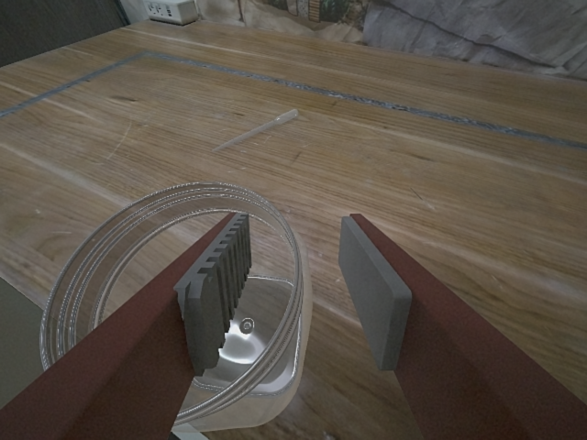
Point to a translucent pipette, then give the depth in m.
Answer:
(250, 133), 0.320 m

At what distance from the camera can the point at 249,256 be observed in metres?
0.07

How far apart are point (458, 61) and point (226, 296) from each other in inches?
27.27

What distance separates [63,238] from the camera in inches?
8.88

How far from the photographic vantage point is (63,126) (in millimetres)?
342

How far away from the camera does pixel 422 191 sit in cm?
26.3

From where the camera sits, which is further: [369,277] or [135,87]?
[135,87]

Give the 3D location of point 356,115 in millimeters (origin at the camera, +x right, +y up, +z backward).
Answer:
(105, 176, -360)

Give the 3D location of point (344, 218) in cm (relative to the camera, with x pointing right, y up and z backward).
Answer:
(1.7, 0.0, -7.0)

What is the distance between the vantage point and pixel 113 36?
0.59m

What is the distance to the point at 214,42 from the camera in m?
0.56

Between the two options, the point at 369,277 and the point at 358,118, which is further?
the point at 358,118

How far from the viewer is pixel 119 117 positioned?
0.36 metres

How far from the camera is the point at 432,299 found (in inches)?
1.28

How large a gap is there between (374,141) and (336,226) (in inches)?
6.61

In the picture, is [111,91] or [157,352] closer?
[157,352]

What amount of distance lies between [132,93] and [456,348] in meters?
0.56

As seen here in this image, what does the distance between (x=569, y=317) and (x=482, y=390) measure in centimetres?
27.5
